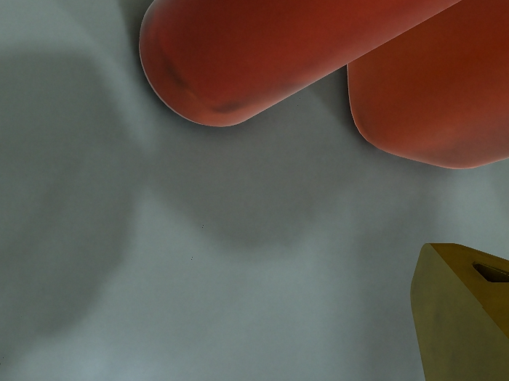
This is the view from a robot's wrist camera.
gripper has to go left to reach the spot at pixel (33, 308)?
=> Yes.
Operator question: is the spot at pixel (386, 247) on the right of the gripper?
=> Yes.
From the camera, how far is the spot at pixel (33, 308)?
=> Around 17.6 centimeters.
Tell me how much farther the gripper must advance to line up with the spot at pixel (386, 247).
=> Around 10.4 centimeters.
Would a 4 centimeters advance of the TCP along its approach vector fall short of the spot at pixel (201, 45)?
=> Yes.
